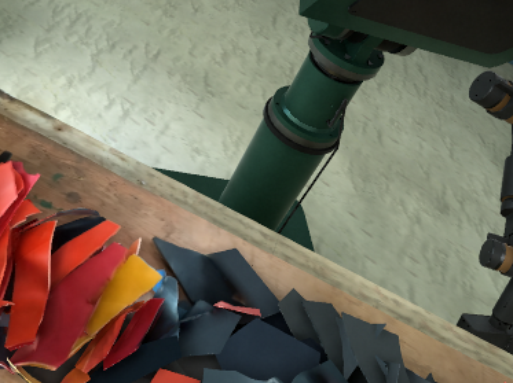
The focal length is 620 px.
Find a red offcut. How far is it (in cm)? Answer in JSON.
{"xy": [36, 291], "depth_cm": 54.9}
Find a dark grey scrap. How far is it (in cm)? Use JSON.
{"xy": [237, 282], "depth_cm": 68.0}
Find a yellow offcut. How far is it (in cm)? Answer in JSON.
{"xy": [136, 282], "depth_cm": 59.9}
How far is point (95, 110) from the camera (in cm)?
190.8
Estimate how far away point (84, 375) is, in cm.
53.3
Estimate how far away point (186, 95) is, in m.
2.132
